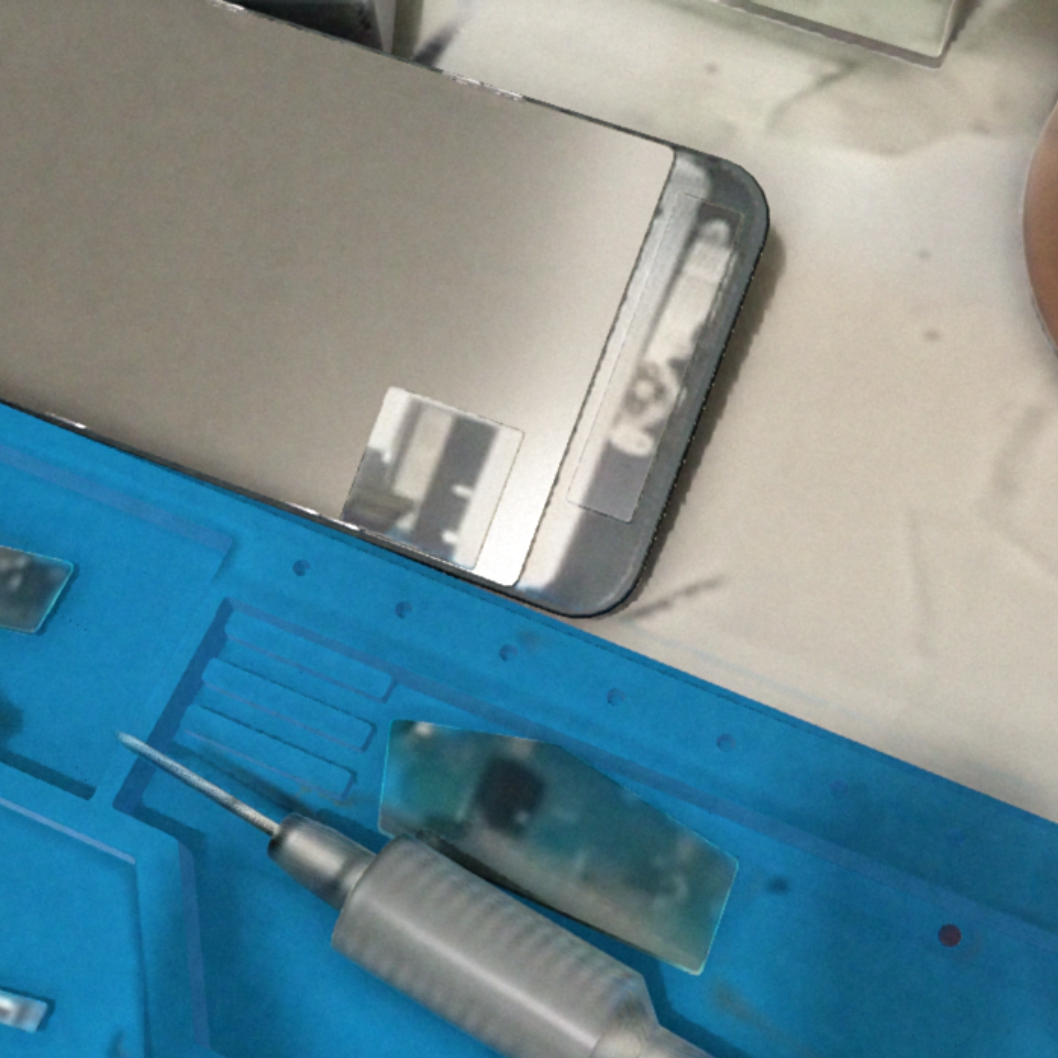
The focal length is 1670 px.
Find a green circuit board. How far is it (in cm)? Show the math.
Position in the image: (552, 838)
Endpoints: (386, 751), (724, 904)
Size in pixels = √((724 - 386)² + (904 - 751)²) = 371 px
Physical size ≈ 4.7 cm
Depth = focal length × physical size / size in pixels = 1670 × 4.7 / 371 = 21.2 cm
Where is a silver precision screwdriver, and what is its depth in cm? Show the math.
Position in the image: (416, 929)
Endpoints: (485, 1047), (556, 924)
Size in pixels = √((556 - 485)² + (1047 - 924)²) = 142 px
Physical size ≈ 1.6 cm
Depth = focal length × physical size / size in pixels = 1670 × 1.6 / 142 = 18.8 cm
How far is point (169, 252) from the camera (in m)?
0.232
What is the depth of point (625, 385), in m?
0.221
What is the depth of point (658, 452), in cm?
22.0
